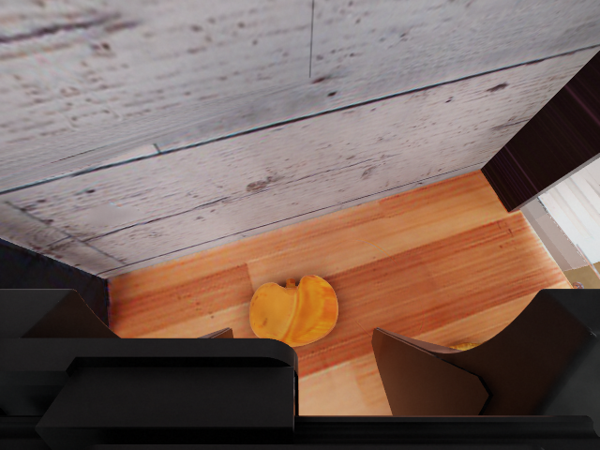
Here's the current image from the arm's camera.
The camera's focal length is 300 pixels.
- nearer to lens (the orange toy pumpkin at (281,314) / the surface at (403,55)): surface at (403,55)
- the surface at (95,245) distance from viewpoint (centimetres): 18.0
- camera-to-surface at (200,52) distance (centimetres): 9.5
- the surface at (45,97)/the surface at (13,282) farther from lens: surface at (13,282)
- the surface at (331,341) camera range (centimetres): 21.2
